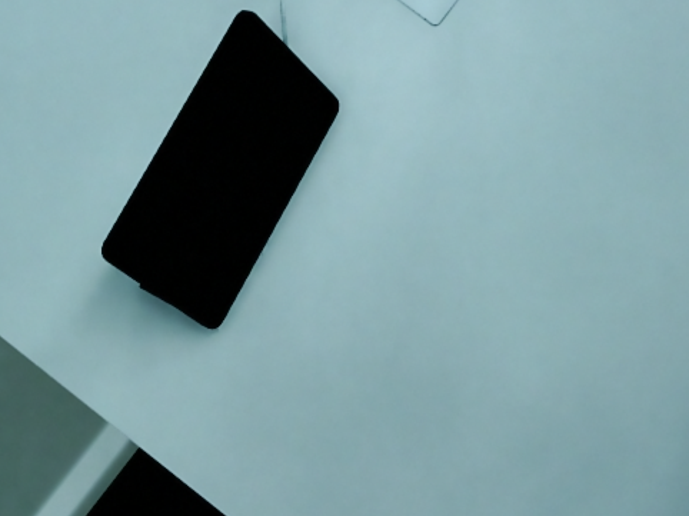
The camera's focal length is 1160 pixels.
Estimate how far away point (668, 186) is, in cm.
102.7
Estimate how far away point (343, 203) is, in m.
1.011
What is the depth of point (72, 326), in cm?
98.0
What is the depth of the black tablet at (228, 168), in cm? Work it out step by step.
Actual span: about 23.2 cm
Opposite edges: (155, 295), (295, 54)
Span in pixels = sqrt((295 - 155)^2 + (295 - 54)^2) = 279 px
Depth = focal length * actual span / span in pixels = 1160 * 23.2 / 279 = 96.5 cm
